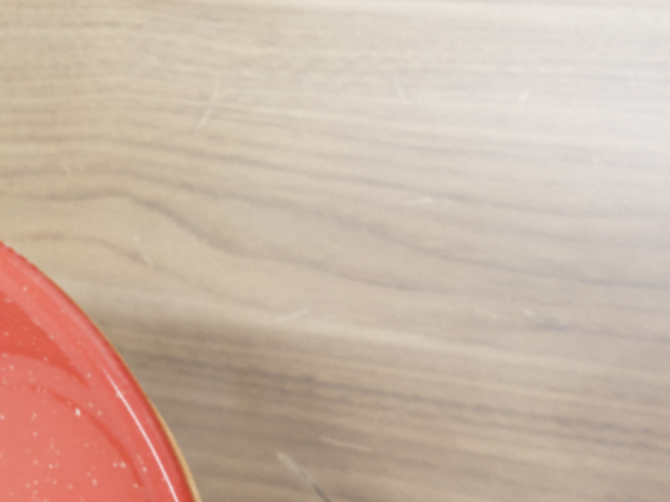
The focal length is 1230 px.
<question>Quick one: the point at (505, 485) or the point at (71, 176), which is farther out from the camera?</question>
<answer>point at (71, 176)</answer>
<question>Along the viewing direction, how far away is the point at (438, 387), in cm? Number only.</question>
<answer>40.3</answer>
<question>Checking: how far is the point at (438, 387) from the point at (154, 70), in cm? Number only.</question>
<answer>15.1</answer>
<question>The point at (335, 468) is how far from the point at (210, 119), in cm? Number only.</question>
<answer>12.9</answer>
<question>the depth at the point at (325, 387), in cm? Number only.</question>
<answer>41.8</answer>
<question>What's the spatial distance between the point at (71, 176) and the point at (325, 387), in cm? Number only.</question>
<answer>12.6</answer>
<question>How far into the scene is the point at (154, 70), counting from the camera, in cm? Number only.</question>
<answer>44.0</answer>
